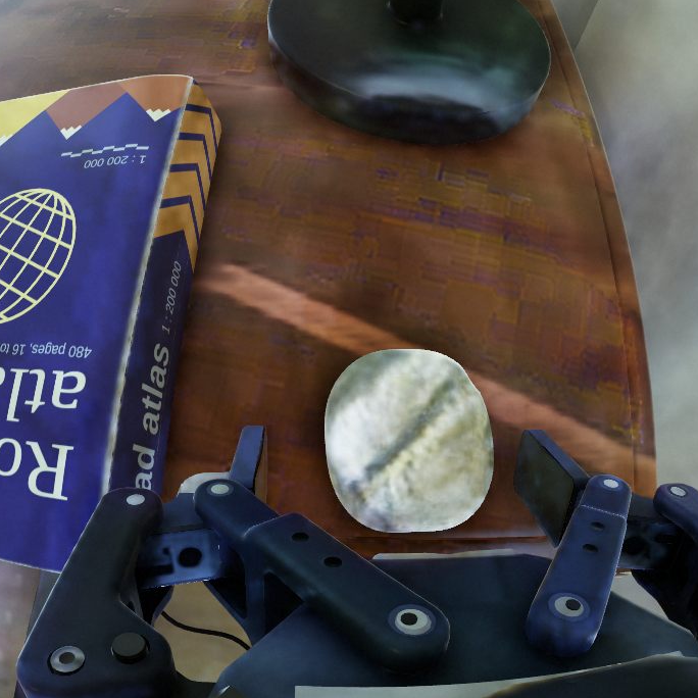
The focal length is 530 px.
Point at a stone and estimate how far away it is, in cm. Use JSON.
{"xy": [420, 453], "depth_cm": 15.1}
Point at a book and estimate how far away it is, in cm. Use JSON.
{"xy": [69, 201], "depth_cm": 17.2}
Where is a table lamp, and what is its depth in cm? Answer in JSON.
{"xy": [330, 29], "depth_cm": 21.2}
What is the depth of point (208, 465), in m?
0.178
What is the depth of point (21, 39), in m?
0.248
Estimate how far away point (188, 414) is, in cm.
18.3
